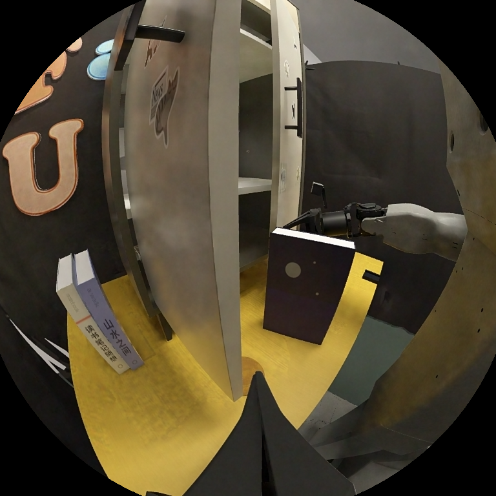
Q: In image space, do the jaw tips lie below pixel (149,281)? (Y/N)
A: Y
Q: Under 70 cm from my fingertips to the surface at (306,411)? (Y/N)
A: Y
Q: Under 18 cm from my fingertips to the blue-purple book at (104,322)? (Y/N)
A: N
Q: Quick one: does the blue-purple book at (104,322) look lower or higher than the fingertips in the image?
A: higher
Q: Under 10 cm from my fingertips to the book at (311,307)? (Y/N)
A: N
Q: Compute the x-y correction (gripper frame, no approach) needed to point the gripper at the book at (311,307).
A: 13.0 cm right, then 13.3 cm down
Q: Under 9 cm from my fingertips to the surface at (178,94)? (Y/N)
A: N
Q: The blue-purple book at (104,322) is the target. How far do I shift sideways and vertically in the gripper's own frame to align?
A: 26.2 cm left, then 10.5 cm down
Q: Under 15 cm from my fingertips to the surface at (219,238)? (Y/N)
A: Y
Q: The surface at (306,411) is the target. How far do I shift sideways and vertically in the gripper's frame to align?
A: 10.8 cm right, then 28.1 cm down
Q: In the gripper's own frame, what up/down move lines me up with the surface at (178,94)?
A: 15.0 cm up
